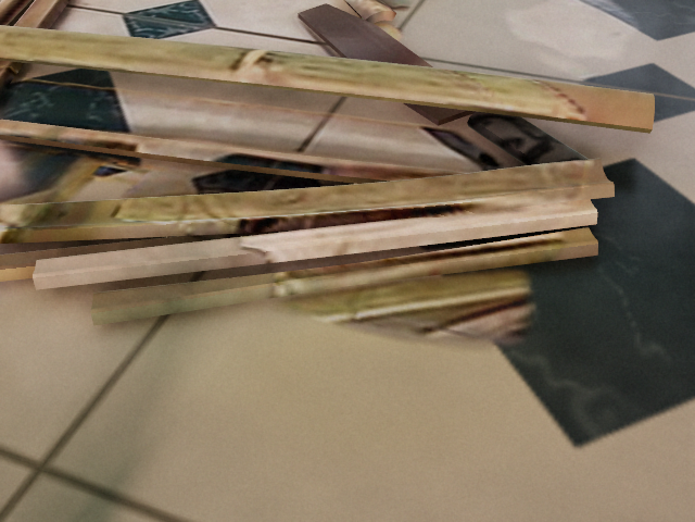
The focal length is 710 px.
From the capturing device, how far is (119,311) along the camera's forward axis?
0.260 m

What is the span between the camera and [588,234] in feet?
0.928

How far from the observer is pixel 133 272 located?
0.882ft

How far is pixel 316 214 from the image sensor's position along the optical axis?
0.940 feet

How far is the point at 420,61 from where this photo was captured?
0.402 metres

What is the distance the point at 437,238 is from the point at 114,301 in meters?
0.125

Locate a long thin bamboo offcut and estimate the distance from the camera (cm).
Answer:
(397, 172), 31.2 cm

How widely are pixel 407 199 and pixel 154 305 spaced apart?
10.9 cm

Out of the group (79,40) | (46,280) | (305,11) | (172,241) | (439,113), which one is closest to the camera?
(46,280)

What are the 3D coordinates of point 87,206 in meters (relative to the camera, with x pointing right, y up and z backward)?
(-0.111, 0.023, -0.304)

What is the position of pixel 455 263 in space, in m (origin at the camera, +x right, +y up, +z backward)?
(0.042, -0.001, -0.274)

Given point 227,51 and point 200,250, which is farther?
point 227,51

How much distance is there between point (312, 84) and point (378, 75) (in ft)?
0.111

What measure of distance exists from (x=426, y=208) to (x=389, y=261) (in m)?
0.028

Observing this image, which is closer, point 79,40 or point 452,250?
point 452,250

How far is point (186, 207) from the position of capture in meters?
0.301

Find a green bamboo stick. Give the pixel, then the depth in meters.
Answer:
(463, 95), 0.341 meters

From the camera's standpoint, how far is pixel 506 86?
0.341 meters

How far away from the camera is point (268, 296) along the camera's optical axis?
0.269 metres
